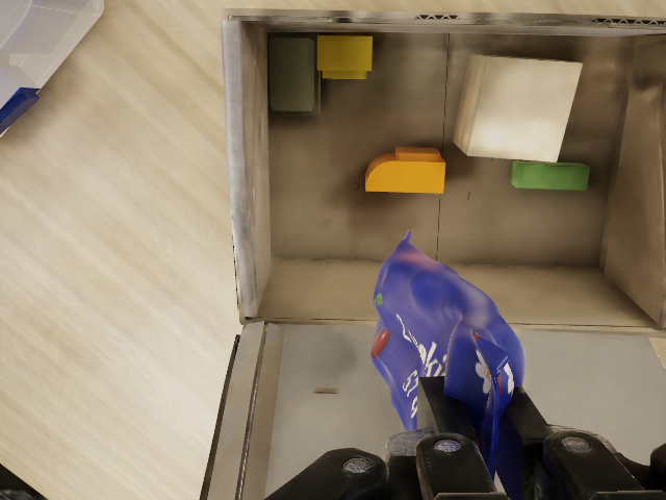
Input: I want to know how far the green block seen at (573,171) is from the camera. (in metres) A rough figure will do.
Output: 0.38
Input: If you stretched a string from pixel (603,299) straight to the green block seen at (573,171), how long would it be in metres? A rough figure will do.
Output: 0.08
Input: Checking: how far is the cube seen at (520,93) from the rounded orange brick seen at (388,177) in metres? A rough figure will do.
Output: 0.09
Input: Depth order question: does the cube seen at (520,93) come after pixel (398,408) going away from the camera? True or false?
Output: True.
